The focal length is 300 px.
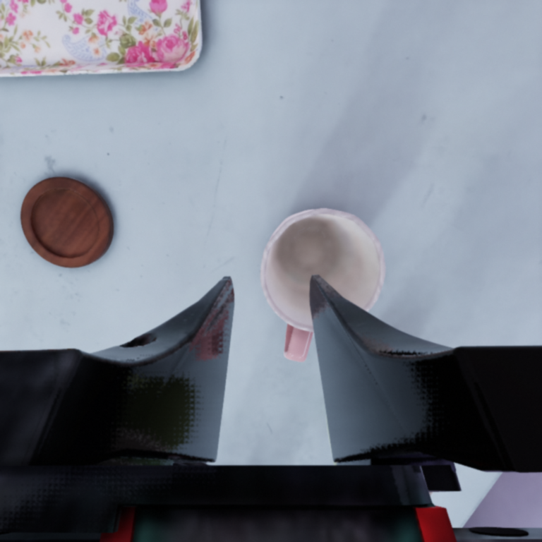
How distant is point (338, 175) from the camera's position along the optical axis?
0.29m

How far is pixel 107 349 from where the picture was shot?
0.07m

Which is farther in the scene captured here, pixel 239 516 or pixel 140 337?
pixel 140 337

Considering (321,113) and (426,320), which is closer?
(321,113)

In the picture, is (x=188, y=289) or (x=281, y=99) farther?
(x=188, y=289)

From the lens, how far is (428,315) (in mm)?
319

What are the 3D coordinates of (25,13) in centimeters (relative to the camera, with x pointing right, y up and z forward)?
(-22.0, 23.0, 26.4)

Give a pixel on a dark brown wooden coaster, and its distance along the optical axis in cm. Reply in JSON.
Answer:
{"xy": [71, 235], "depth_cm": 30.2}

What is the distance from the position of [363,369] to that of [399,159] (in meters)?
0.27

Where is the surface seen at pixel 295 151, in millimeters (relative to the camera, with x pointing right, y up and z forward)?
(24, 116, 287)

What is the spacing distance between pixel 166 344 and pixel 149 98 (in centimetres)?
29.1

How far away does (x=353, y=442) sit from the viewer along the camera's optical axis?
0.08 meters

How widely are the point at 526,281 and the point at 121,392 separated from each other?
1.289 feet

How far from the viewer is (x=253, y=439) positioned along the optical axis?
0.36 meters

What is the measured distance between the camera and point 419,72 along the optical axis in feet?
0.89

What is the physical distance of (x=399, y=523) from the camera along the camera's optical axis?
2.6 cm

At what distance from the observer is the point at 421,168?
288mm

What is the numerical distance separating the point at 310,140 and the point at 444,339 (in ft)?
0.84
